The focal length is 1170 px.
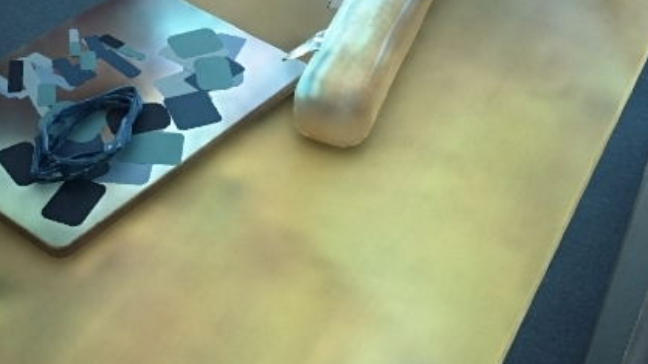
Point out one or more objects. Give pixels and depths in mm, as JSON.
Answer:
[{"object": "laptop", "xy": [196, 101], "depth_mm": 1023}]

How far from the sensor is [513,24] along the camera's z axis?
1.17m

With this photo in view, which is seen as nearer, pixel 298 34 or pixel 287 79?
pixel 287 79

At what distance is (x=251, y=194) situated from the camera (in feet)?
3.15

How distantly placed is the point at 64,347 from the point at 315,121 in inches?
11.48

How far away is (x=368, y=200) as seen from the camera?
3.164ft

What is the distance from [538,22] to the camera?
1.18m

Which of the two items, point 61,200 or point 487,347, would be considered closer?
point 487,347

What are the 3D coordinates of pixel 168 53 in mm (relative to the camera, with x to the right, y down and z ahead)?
(-143, -118, 1072)

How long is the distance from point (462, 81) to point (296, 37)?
16.6 centimetres

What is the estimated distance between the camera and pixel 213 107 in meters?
1.02

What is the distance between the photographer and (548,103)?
3.535 ft

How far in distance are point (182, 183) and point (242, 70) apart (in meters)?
0.15

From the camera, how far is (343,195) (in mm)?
967

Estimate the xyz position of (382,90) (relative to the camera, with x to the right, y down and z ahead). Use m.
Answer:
(0.051, -0.080, 1.018)

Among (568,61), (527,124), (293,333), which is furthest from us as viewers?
(568,61)

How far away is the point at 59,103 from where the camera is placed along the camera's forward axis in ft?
3.31

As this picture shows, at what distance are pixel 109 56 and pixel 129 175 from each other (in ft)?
0.54
